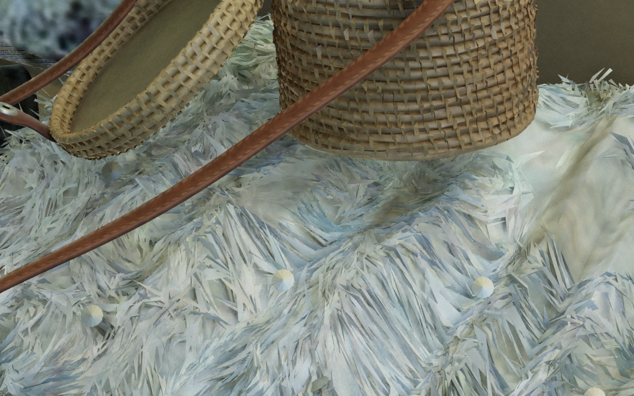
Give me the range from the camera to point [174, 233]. Approx. 995 millimeters.
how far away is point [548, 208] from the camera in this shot Approx. 1045 millimeters.
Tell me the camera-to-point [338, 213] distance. Approx. 1038 millimeters.
